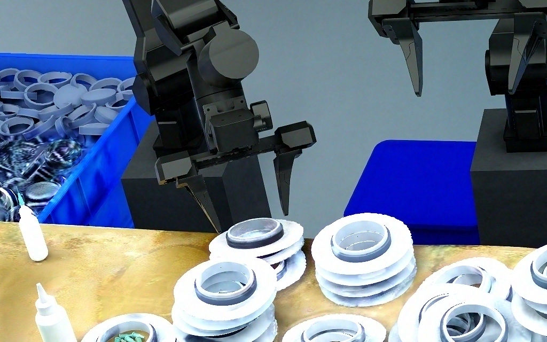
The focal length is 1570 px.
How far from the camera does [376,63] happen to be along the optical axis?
346.8 centimetres

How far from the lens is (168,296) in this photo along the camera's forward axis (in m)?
1.820

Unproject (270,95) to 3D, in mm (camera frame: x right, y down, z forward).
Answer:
(-6, -164, 3437)

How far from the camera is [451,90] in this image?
3.316 m

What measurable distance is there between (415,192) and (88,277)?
1.989 ft

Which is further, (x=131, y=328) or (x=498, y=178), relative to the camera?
(x=498, y=178)

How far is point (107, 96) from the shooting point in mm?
2980

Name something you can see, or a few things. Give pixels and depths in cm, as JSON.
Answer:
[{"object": "white ring", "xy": [278, 237], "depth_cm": 181.4}]

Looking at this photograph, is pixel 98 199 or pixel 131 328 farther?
pixel 98 199

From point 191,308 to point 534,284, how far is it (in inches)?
14.58

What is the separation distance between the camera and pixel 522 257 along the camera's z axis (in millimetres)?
1757

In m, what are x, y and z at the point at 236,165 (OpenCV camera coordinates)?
(-0.048, -0.007, 2.073)

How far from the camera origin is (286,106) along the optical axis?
133.34 inches

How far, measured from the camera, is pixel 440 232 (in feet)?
7.353

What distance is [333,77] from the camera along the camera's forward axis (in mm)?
3451

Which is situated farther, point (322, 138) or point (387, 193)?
point (322, 138)

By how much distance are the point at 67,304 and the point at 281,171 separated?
296mm

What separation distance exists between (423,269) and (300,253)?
5.95 inches
